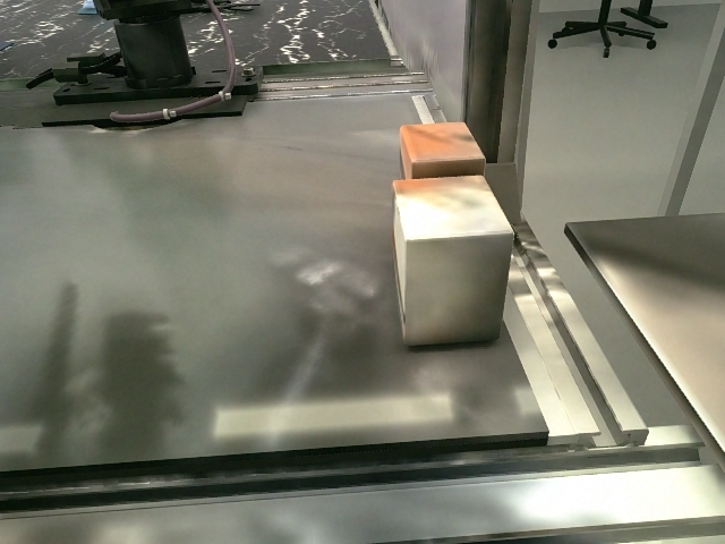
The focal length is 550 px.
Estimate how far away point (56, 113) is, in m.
0.520
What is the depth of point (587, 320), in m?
1.404
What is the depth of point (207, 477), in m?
0.212
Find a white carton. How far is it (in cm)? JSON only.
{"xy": [455, 253], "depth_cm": 22.1}
